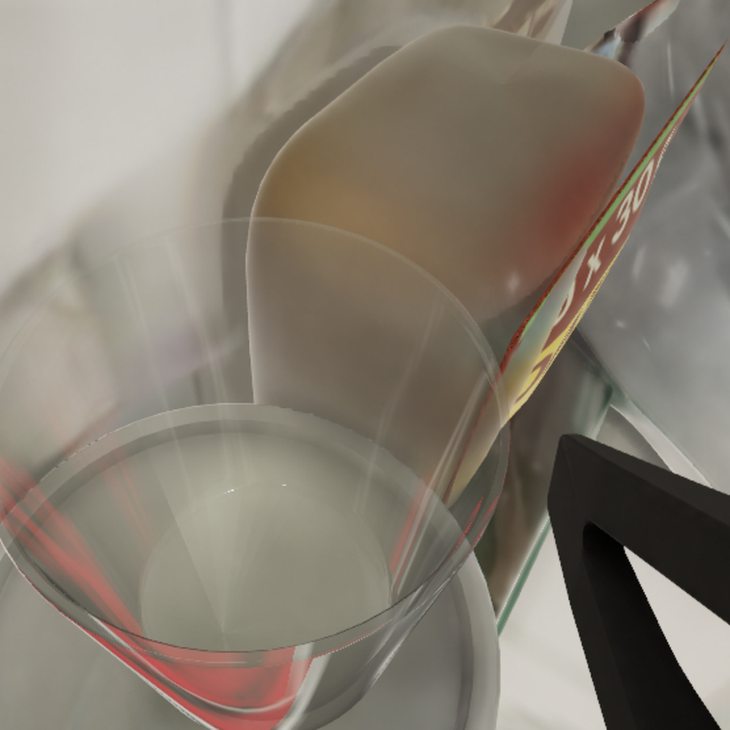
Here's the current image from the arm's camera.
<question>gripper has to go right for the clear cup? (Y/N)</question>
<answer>N</answer>
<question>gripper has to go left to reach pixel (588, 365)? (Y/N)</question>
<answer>N</answer>
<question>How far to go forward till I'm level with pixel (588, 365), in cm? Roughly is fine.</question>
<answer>16 centimetres</answer>
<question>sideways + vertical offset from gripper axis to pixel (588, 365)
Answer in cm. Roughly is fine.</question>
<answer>12 centimetres to the right; 7 centimetres down</answer>
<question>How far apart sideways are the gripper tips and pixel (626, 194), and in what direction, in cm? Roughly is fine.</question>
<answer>9 centimetres to the right</answer>
